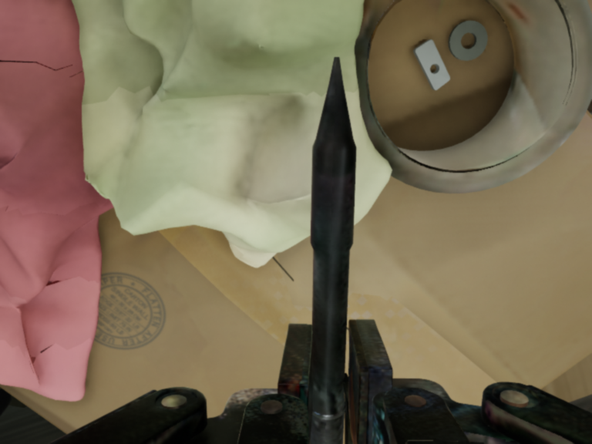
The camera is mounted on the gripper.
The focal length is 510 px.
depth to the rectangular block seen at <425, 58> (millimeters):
250
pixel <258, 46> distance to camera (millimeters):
148
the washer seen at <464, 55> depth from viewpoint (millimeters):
250
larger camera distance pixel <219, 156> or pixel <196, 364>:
pixel <196, 364>
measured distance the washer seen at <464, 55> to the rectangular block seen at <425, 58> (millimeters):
19
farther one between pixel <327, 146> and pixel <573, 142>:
pixel <573, 142>
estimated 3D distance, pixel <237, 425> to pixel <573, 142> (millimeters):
246
